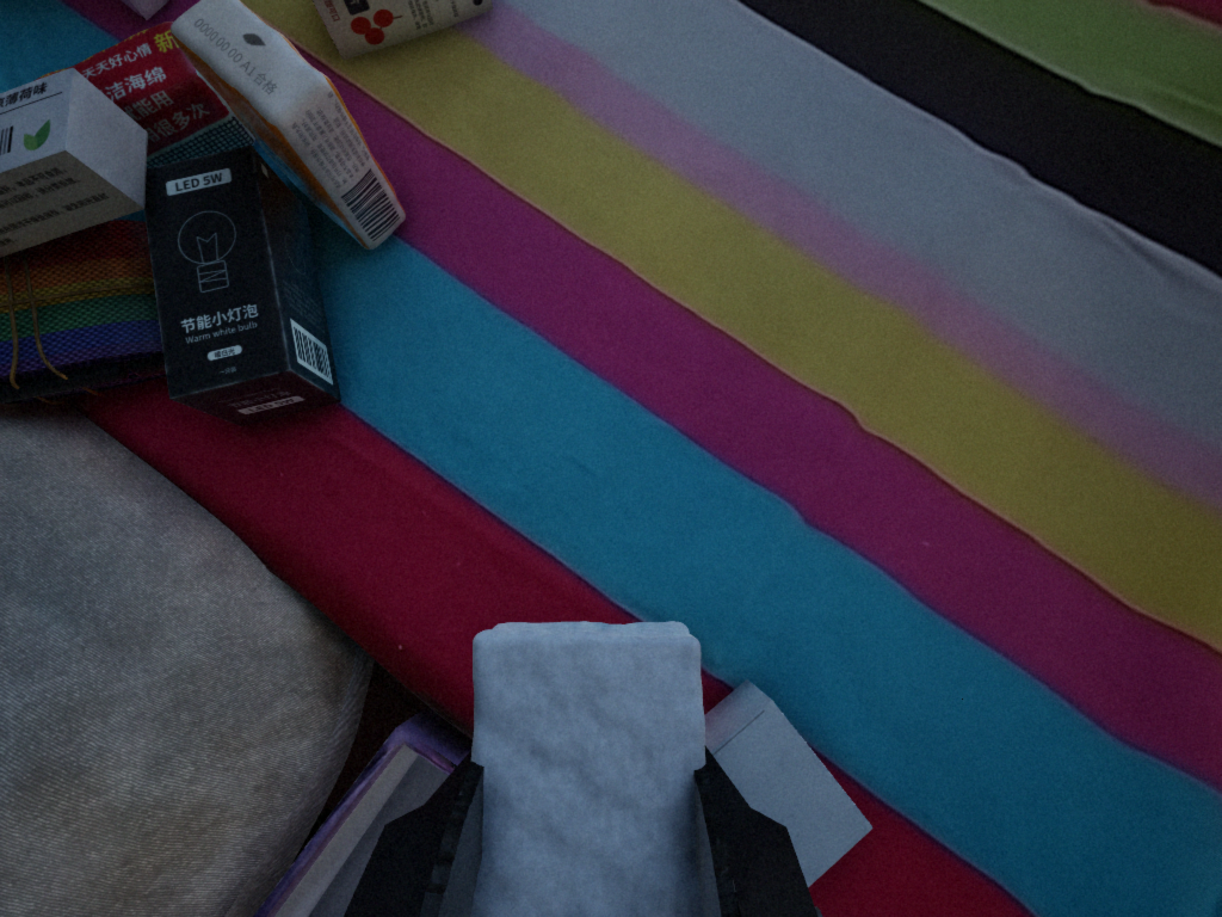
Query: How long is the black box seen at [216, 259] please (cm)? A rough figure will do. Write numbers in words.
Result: nine centimetres
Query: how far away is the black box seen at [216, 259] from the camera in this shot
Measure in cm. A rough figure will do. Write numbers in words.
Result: twenty centimetres
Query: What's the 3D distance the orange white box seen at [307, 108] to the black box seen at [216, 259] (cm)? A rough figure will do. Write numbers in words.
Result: six centimetres
